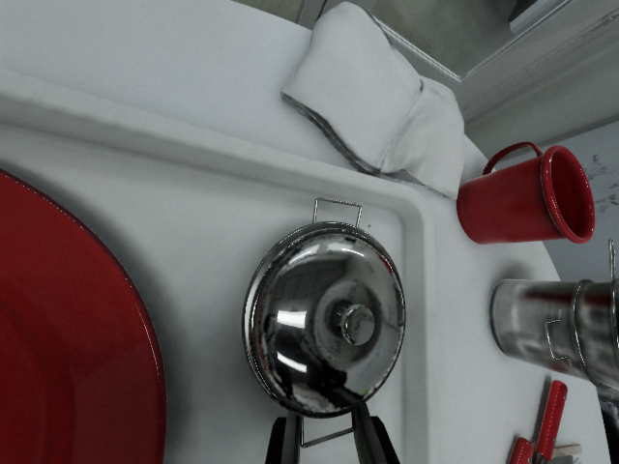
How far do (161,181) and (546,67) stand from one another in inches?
61.09

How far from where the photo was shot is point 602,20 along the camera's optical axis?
2.563ft

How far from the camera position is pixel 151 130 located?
0.111 metres

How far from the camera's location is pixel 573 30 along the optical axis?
0.818 m

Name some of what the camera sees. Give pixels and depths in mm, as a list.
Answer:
- small steel pot [327,225]: 122 mm
- red mug [542,194]: 186 mm
- tall steel pot [539,307]: 212 mm
- beige utensil [566,450]: 264 mm
- white cloth [420,149]: 199 mm

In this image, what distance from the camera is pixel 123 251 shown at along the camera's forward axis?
0.117m

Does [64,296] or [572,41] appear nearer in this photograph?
[64,296]

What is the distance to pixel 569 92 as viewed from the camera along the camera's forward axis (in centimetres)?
91.7

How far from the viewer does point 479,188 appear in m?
0.234

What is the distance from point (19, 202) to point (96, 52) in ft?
0.347

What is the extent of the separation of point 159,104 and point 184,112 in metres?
0.014

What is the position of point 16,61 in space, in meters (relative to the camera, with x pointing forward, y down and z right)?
(0.116, -0.091, -0.156)

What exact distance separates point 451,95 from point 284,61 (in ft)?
0.658

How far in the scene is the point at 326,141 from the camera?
192 millimetres

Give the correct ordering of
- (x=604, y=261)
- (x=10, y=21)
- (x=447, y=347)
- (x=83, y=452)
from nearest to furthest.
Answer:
(x=83, y=452) → (x=10, y=21) → (x=447, y=347) → (x=604, y=261)

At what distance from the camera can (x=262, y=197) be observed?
0.152m

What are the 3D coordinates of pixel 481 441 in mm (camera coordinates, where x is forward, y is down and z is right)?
(214, 205, 168)
